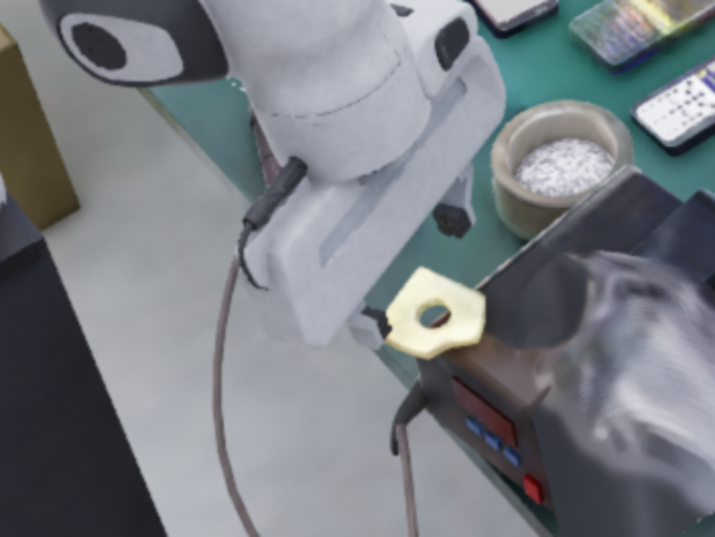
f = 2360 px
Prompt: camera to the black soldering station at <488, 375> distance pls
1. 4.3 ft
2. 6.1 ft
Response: 1

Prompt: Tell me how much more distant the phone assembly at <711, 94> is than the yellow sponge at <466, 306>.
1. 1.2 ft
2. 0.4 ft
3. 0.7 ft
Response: 3

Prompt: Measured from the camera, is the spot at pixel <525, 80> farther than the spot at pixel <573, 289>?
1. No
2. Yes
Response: 2

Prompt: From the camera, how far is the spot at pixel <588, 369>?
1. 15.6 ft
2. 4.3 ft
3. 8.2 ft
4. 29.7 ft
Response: 2

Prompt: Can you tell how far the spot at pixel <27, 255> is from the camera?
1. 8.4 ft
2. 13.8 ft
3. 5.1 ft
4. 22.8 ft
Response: 3

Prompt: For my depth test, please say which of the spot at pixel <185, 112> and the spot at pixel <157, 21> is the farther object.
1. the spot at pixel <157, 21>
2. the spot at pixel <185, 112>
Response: 2

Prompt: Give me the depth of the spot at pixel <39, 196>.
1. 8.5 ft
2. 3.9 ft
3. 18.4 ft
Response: 1

